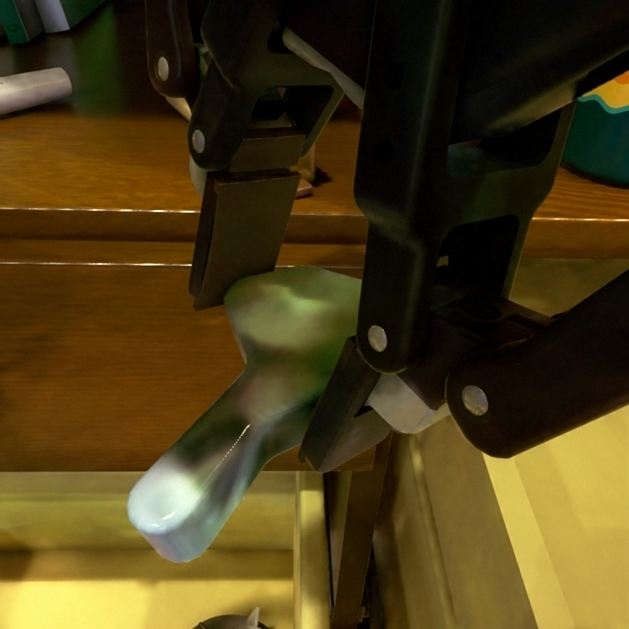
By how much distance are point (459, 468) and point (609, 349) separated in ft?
0.573

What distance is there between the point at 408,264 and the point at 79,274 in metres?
0.164

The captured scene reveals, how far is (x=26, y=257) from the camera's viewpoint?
0.694ft

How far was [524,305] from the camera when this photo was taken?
15.21 inches

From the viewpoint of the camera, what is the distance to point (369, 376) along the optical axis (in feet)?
0.333

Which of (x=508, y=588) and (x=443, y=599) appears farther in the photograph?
(x=443, y=599)

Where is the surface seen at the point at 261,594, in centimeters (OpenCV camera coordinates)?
(-3.8, 20.3, 42.6)

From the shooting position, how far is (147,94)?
31.3 centimetres

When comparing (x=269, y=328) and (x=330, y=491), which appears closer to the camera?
(x=269, y=328)

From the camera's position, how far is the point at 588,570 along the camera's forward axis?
0.243 metres

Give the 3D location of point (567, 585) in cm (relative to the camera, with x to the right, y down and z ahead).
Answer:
(10.2, 11.0, 23.8)

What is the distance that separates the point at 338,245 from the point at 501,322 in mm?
142

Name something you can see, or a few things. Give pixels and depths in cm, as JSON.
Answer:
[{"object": "white marker", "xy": [10, 96], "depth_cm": 27.5}]

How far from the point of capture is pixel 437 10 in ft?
0.209

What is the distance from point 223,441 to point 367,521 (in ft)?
0.819

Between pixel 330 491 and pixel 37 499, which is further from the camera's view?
pixel 330 491

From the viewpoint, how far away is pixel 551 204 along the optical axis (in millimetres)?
232

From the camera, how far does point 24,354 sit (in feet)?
0.771
